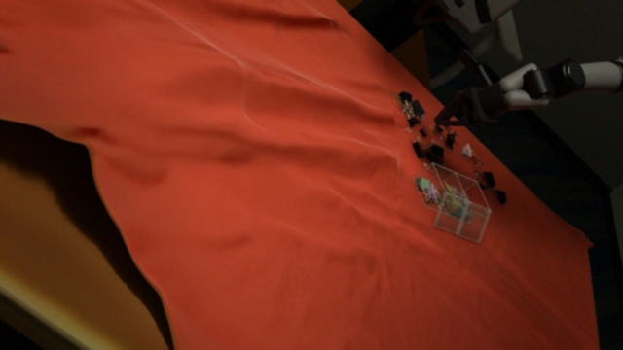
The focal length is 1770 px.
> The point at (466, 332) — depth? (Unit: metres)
3.10
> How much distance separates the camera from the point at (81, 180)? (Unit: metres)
2.41
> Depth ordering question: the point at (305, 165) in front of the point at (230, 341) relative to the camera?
Nope.
